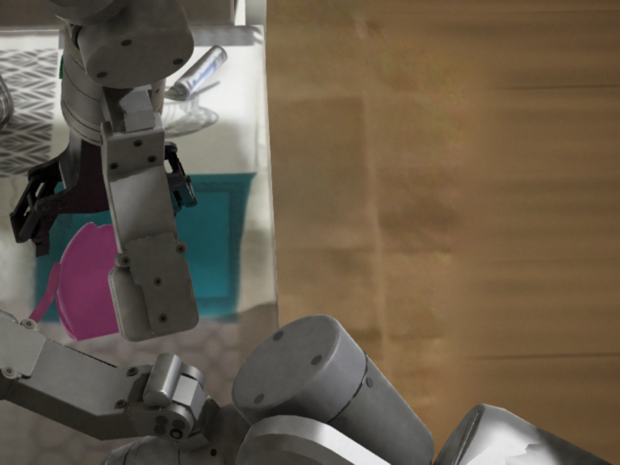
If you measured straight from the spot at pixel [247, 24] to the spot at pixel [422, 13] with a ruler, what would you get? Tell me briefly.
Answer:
I get 1.35 m.
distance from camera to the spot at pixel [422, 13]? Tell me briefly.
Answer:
Approximately 3.08 m.
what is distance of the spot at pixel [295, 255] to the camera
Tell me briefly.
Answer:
2.75 m, roughly.
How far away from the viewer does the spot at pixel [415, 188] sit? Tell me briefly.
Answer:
Looks like 2.84 m.
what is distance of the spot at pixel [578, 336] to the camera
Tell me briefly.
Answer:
Depth: 2.66 m.
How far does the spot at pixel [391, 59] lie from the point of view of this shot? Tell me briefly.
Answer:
Roughly 3.01 m.
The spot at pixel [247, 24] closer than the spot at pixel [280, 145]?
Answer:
yes
